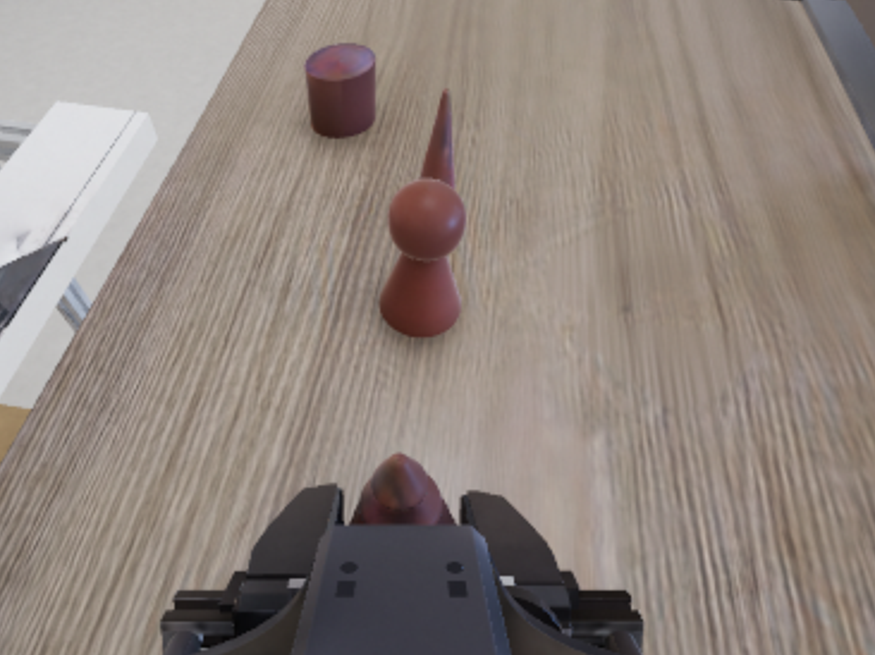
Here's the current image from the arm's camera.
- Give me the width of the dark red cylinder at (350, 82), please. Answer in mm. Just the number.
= 39
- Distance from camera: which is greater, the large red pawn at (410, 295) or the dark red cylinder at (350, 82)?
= dark red cylinder
